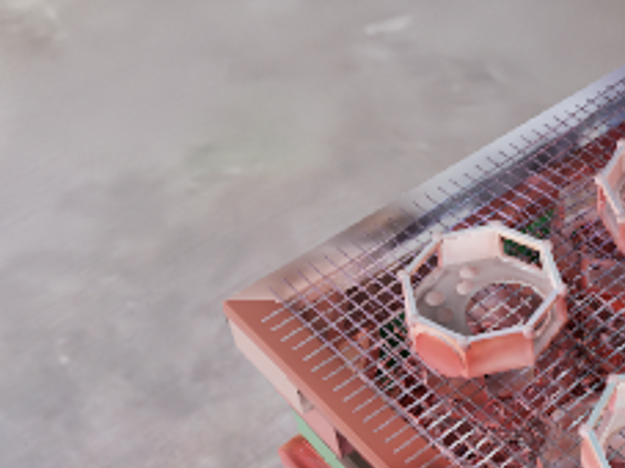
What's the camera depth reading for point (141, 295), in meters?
2.14
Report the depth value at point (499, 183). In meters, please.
1.07
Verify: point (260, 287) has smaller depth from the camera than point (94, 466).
Yes.
